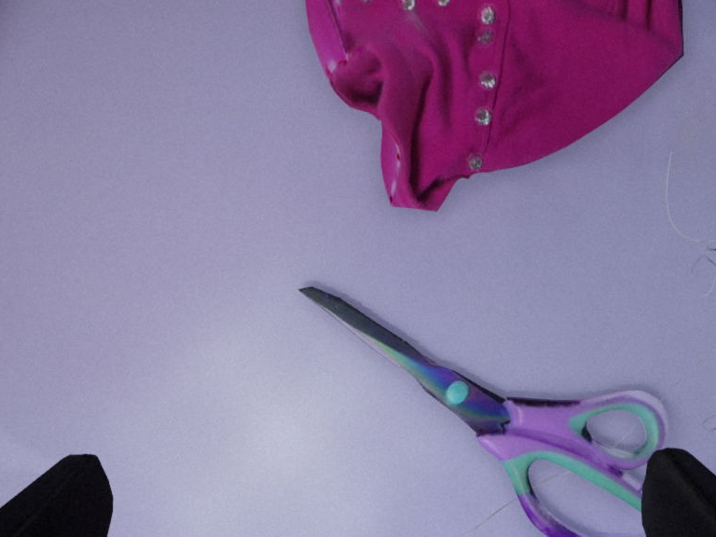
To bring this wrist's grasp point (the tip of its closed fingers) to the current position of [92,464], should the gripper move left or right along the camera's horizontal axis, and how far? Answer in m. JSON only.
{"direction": "left", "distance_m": 0.047}

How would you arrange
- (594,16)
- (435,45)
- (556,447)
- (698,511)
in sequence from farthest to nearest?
1. (556,447)
2. (594,16)
3. (435,45)
4. (698,511)

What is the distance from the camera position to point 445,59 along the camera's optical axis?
0.776 ft

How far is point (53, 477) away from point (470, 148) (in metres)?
0.216

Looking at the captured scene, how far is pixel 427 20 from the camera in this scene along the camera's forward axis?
0.785 ft

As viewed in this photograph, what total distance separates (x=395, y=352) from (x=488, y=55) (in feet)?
0.469

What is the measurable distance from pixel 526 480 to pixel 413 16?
0.221 metres

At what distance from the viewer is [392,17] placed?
238 millimetres

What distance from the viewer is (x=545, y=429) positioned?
0.286m

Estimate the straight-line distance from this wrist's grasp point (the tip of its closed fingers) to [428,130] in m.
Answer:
0.185

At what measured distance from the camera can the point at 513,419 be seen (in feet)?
0.944

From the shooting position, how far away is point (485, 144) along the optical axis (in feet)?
0.886

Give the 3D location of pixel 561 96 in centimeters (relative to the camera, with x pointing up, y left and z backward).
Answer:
(8.0, -9.5, -27.2)

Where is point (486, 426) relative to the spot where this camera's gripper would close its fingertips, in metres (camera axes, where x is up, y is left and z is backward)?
(-0.043, -0.060, -0.187)

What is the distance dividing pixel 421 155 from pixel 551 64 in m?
0.071

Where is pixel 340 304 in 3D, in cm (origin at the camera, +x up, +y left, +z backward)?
(-1.7, 0.8, -28.8)

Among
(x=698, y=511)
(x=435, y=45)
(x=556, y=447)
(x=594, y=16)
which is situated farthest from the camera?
(x=556, y=447)

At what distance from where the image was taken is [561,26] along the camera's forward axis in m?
0.256

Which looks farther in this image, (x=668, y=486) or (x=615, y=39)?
(x=615, y=39)

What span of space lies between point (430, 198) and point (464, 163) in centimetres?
2.3

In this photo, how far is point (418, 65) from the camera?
0.752 ft

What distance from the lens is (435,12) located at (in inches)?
9.57

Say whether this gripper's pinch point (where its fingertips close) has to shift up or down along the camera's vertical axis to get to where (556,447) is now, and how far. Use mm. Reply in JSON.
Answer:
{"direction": "down", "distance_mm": 52}

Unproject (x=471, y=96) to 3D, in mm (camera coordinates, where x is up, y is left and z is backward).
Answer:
(75, -50, -256)

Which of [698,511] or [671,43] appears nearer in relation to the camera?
[698,511]

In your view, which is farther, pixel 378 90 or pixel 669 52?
pixel 669 52

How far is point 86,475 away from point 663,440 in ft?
0.898
